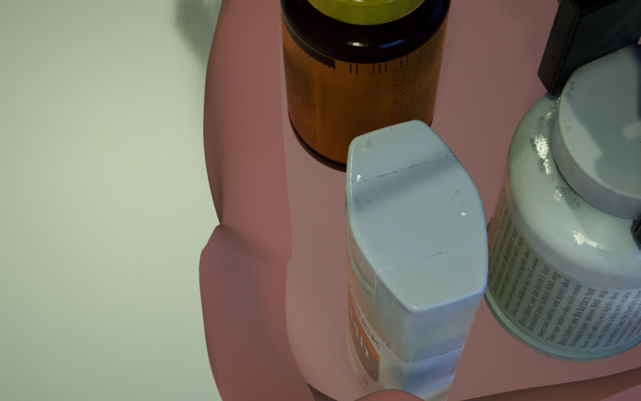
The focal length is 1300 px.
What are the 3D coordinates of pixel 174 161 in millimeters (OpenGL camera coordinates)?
(-49, 13, -437)

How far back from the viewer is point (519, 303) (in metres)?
0.343

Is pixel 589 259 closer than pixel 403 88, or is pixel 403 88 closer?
pixel 589 259

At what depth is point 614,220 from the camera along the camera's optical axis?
0.297 meters

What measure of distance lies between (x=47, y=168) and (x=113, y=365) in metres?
0.073

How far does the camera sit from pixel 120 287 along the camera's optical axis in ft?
1.380

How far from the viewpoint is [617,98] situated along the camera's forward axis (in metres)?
0.290

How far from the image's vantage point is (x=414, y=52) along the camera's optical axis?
0.360 metres

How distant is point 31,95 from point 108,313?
84mm

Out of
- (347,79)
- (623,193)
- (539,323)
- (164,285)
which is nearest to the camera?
(623,193)

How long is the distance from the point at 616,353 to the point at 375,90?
3.91 inches

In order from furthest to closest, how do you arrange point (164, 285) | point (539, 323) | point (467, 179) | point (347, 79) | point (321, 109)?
1. point (164, 285)
2. point (321, 109)
3. point (347, 79)
4. point (539, 323)
5. point (467, 179)

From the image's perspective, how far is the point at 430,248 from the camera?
296 millimetres

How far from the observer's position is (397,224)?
29.8cm

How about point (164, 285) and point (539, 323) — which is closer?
point (539, 323)

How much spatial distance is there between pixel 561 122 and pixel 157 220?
0.179 metres

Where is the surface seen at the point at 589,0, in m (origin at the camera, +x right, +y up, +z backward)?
(0.056, 0.041, -0.270)

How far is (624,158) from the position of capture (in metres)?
0.284

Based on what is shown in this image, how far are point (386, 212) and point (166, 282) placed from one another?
14.0cm

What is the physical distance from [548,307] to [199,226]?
0.139m

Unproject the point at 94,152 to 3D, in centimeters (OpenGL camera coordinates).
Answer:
(-7.6, 1.6, -43.9)

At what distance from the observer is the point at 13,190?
43.4cm
